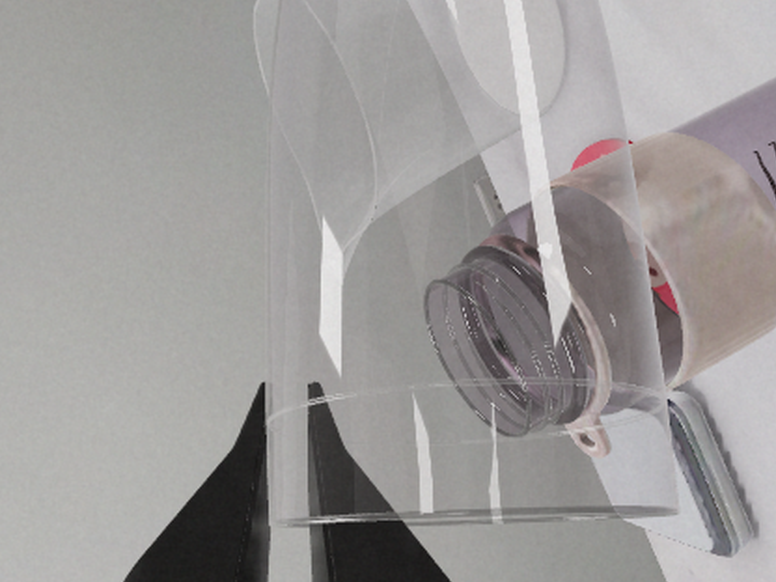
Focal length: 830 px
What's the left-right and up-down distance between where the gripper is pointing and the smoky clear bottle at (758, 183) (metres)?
Shift 0.147 metres right and 0.030 metres up.

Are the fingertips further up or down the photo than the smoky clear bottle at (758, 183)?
The fingertips are further down in the photo.

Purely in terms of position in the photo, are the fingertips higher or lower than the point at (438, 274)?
The fingertips are lower in the photo.

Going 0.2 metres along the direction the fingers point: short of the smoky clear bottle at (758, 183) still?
no

